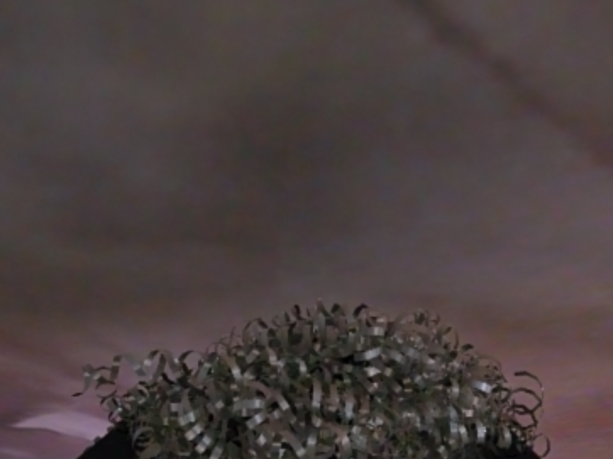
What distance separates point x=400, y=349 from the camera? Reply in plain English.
Point x=400, y=349 sits about 9 centimetres away.
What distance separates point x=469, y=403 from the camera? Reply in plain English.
Point x=469, y=403 sits about 9 centimetres away.
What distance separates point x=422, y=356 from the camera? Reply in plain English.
Point x=422, y=356 sits about 9 centimetres away.
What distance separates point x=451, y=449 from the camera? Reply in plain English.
Point x=451, y=449 sits about 9 centimetres away.
